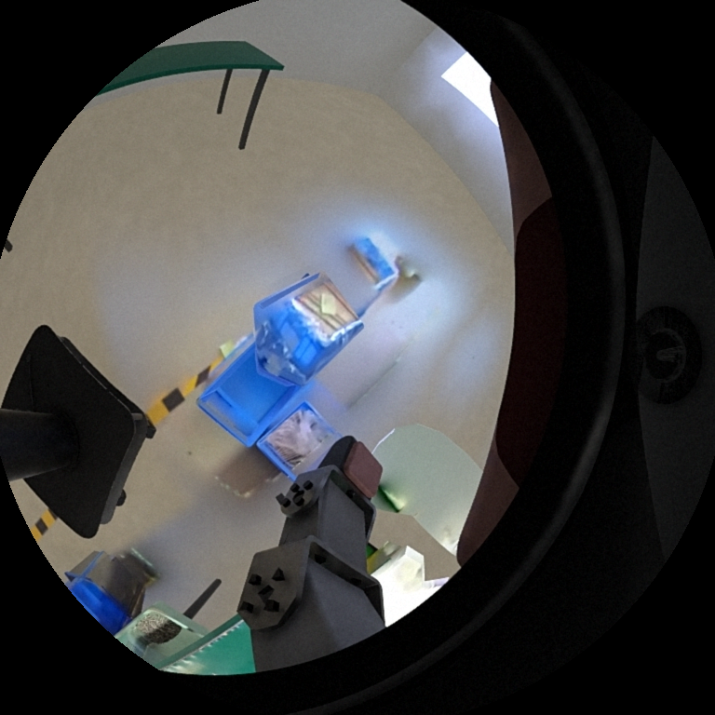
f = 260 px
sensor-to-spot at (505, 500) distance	0.013 meters
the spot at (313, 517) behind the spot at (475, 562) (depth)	0.064 meters
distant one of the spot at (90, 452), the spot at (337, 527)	the spot at (90, 452)
